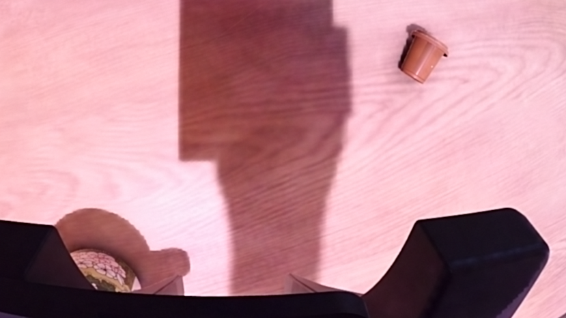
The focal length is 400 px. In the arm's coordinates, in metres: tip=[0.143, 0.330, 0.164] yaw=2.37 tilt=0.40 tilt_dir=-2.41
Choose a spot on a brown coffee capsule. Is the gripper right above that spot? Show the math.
Brown coffee capsule: pixel (420, 54)
Spot straight below the gripper: (228, 203)
Error right in the picture ~ 0.130 m
Error up in the picture ~ 0.100 m
Picture right, in the arm's axes = (cos(yaw), sin(yaw)) = (cos(2.37), sin(2.37)) = (-0.717, 0.697)
Picture up, in the arm's axes = (-sin(yaw), cos(yaw)) = (-0.697, -0.717)
Move = error right * picture right + error up * picture up = 0.130 * (-0.717, 0.697) + 0.100 * (-0.697, -0.717) = (-0.163, 0.019) m
New position = tip + move = (0.143, 0.330) + (-0.163, 0.019) = (-0.020, 0.349) m
Distance to move = sqrt((-0.163)**2 + 0.019**2) = 0.164 m
Lined up (within 0.02 m)? 0.164 >= 0.02, so no
